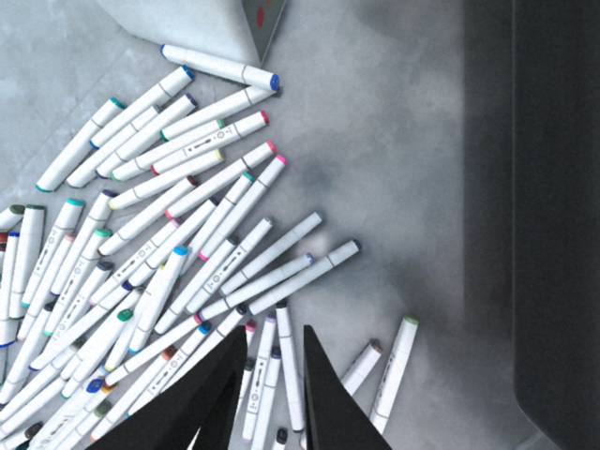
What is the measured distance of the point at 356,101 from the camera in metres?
0.23

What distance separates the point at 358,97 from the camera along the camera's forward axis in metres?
0.23

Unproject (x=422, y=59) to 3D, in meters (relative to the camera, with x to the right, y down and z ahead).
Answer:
(0.139, -0.187, 0.224)

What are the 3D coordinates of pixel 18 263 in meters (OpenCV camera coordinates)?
(-0.359, 0.050, 0.252)

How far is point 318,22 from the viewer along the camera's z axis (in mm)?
232

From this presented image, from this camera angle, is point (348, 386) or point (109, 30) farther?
point (109, 30)

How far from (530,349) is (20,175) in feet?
1.92

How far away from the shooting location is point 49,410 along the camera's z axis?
0.883ft

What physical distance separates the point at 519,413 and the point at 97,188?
0.58 m

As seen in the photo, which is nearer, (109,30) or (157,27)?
(157,27)

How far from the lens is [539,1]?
0.14m

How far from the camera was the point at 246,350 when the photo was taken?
0.08m

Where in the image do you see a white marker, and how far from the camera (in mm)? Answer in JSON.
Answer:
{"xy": [399, 346], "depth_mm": 218}

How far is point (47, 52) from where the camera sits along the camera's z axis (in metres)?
0.26

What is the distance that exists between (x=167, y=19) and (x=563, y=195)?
35.9 cm

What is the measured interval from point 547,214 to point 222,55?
1.059 feet

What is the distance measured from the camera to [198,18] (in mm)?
177
